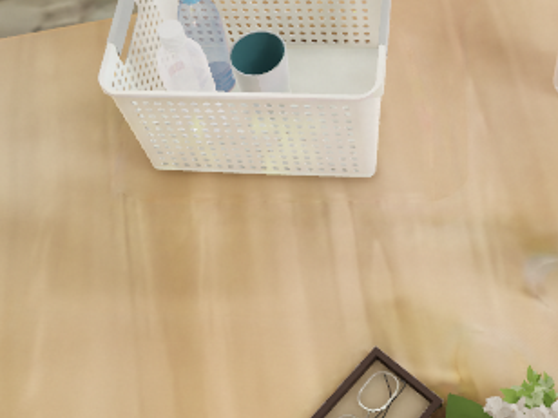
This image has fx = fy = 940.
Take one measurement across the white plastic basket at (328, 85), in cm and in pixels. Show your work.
Actual size ≈ 35.9 cm
Edge pixels: (105, 49), (385, 59)
Apparent size = √((385 − 105)² + (59 − 49)²) = 280 px
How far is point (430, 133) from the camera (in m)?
1.301
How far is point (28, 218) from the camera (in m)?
1.333
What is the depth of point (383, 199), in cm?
125.7
